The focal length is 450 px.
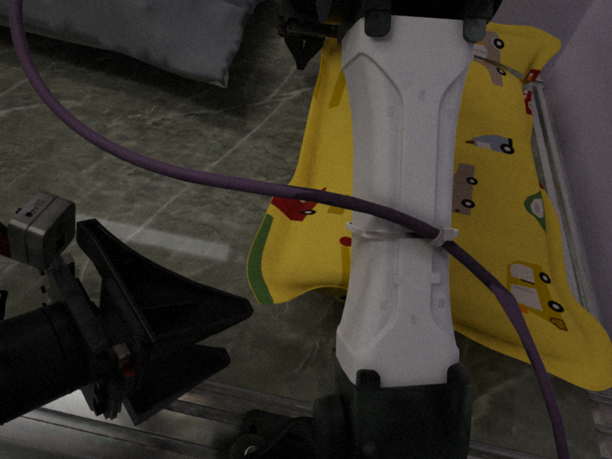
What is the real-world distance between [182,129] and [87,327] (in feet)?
1.240

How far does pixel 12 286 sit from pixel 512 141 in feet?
1.755

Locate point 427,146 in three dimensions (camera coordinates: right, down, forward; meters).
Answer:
(0.063, -0.043, 0.233)

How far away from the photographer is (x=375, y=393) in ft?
0.790

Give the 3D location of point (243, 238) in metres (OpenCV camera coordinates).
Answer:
(-0.069, 0.010, 0.499)

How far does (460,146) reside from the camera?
473 millimetres

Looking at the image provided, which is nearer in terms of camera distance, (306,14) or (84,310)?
(84,310)

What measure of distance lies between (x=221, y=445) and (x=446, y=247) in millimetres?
262

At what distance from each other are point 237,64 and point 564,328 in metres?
0.560

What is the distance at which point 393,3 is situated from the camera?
9.10 inches

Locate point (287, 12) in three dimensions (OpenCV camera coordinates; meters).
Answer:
(-0.023, -0.274, 0.567)

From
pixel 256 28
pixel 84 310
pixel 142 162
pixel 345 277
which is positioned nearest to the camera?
pixel 142 162

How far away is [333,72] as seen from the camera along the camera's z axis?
1.860 feet

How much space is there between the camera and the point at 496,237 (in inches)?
16.06

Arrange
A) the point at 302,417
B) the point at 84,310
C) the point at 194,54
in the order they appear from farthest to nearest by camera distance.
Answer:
the point at 194,54, the point at 302,417, the point at 84,310

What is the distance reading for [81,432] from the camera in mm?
365

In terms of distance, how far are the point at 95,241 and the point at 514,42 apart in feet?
1.977

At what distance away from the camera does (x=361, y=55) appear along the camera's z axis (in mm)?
230

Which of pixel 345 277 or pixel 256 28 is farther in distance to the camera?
pixel 256 28

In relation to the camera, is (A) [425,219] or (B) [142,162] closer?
(B) [142,162]

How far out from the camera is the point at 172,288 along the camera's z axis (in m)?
0.299

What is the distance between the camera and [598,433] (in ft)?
1.418

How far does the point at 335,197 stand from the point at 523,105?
44.7cm
